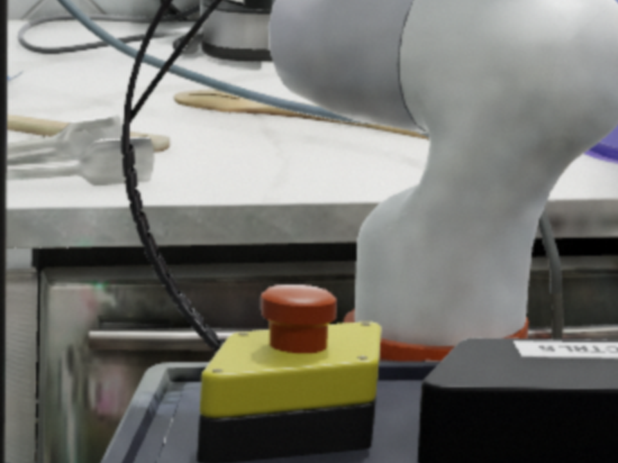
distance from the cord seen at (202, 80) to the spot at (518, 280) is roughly fifty-nine centimetres
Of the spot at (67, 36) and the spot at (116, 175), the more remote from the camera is the spot at (67, 36).
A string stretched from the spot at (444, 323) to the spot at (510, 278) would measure five centimetres.
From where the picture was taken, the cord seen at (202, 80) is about two hundred fifty centimetres away.
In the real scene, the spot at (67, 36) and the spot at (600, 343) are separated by one hundred twelve centimetres, point to point.
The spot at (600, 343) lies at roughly one hundred seventy-eight centimetres from the camera.
